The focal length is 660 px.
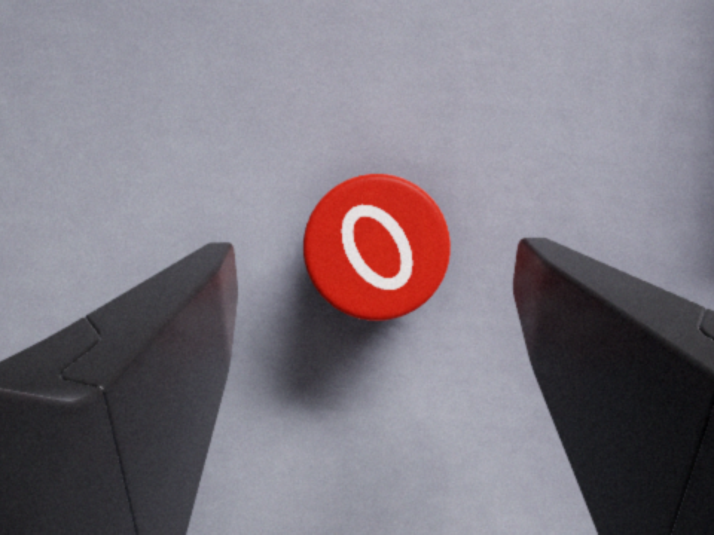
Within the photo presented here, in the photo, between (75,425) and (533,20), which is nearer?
(75,425)

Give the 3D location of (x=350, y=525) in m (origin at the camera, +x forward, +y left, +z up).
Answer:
(0.156, 0.002, -0.061)

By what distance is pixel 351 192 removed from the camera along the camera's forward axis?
126 millimetres

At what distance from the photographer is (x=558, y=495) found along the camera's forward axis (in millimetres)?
157

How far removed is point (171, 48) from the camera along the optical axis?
0.153 metres

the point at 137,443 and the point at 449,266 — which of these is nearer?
the point at 137,443

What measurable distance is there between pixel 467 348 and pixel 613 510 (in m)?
0.074

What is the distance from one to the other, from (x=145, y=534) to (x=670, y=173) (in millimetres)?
137

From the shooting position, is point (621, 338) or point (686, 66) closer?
point (621, 338)

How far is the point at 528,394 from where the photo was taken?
156 millimetres

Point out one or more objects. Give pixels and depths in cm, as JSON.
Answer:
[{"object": "red cylinder", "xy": [393, 268], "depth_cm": 12.6}]

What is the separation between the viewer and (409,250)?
126 mm

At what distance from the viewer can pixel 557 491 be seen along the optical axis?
15.7 cm

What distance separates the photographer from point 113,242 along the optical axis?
153mm

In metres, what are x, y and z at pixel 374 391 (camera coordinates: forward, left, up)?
(0.155, -0.004, -0.029)

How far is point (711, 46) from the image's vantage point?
6.14 inches

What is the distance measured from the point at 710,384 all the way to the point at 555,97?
0.346ft

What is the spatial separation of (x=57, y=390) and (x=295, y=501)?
4.16 inches
